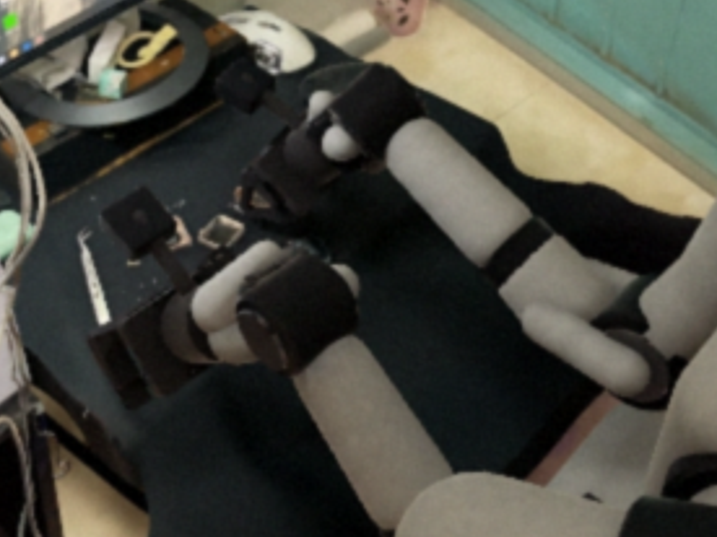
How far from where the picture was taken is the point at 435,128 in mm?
1041

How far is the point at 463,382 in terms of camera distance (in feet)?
3.941

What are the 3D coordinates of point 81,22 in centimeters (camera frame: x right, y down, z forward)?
(-26.4, -23.6, 125.8)

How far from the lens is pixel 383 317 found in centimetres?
124.8

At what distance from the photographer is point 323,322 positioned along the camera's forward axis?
83.7 cm

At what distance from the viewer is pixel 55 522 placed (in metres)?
1.203

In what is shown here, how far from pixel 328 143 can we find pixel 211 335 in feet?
0.691

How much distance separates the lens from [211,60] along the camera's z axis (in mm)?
1365

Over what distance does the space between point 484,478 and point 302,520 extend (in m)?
0.504

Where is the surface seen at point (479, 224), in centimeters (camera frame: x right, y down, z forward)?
(9.4, -3.4, 101.8)

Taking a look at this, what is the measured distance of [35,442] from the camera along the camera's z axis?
1080mm

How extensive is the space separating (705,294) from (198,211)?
56.6cm

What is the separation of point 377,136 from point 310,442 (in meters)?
0.288

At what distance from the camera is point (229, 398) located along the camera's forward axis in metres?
1.164

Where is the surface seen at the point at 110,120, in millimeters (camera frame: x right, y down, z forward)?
(-239, -143, 1276)

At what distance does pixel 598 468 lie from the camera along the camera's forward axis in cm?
110.6
